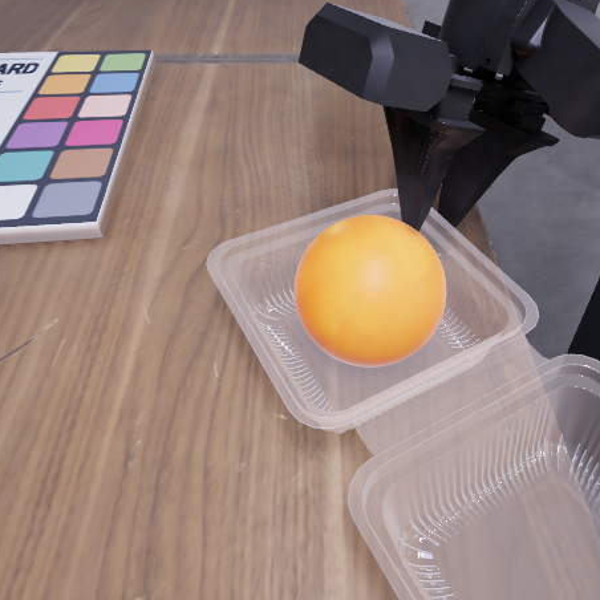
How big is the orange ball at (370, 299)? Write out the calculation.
Actual size ≈ 7.2 cm
Endpoints: (370, 215), (370, 367)
Size in pixels = 367 - 215 = 152 px
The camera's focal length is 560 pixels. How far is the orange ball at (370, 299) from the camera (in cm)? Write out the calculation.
Depth = focal length * actual size / size in pixels = 560 * 7.2 / 152 = 26.5 cm
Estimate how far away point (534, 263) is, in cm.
111.3
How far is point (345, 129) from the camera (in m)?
0.481
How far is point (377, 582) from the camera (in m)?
0.222
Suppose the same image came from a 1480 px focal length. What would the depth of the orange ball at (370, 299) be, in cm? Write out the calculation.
Depth = focal length * actual size / size in pixels = 1480 * 7.2 / 152 = 70.1 cm
